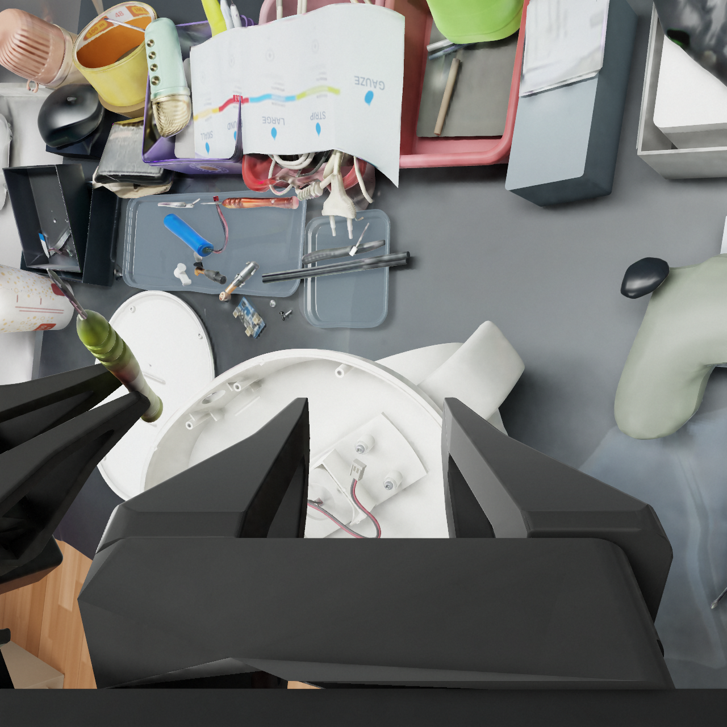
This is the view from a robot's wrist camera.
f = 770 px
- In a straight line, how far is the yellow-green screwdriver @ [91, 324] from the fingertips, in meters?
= 0.090
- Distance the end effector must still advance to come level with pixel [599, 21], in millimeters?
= 382
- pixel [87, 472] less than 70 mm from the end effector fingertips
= No.
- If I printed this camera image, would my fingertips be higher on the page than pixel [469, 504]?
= Yes.
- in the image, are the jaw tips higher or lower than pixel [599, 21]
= Lower.
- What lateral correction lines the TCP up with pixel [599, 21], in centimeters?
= 14.6 to the right
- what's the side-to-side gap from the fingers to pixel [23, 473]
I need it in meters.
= 0.110 to the left
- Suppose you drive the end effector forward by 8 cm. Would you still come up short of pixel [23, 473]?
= No.
